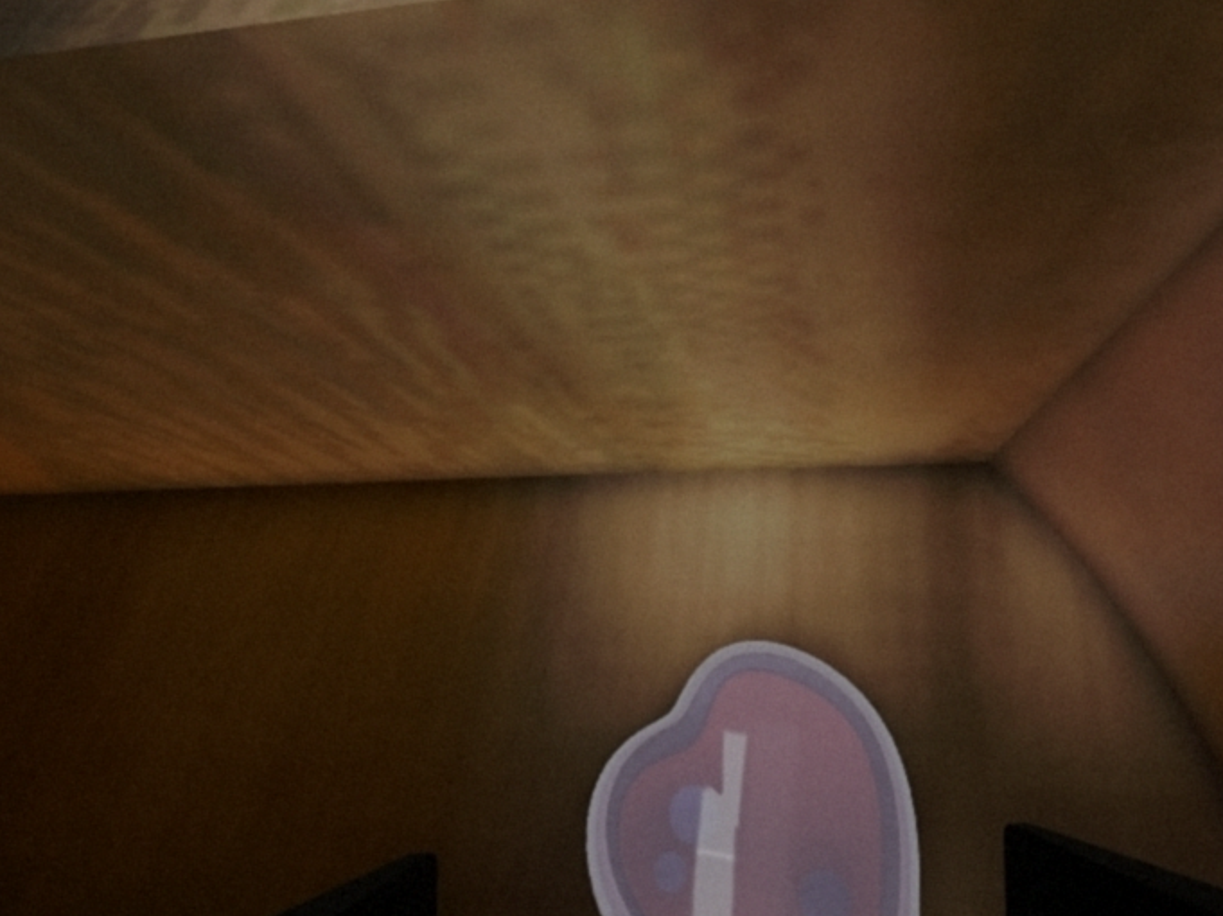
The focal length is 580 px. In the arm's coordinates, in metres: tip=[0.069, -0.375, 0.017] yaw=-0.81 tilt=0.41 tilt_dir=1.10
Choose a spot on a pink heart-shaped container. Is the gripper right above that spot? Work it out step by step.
Pink heart-shaped container: pixel (773, 886)
Where the gripper would land: (741, 831)
Gap right in the image ~ 0.004 m
Gap up in the image ~ -0.007 m
Image right, in the arm's axes = (cos(yaw), sin(yaw)) = (cos(-0.81), sin(-0.81)) = (0.689, -0.724)
Image up, in the arm's axes = (-sin(yaw), cos(yaw)) = (0.724, 0.689)
Move = gap right * image right + gap up * image up = 0.004 * (0.689, -0.724) + (-0.007) * (0.724, 0.689) = (-0.002, -0.008) m
Target = tip + move = (0.069, -0.375) + (-0.002, -0.008) = (0.067, -0.383) m
Distance to move = sqrt((-0.002)**2 + (-0.008)**2) = 0.008 m
Lined up (within 0.02 m)? 0.008 < 0.02, so yes
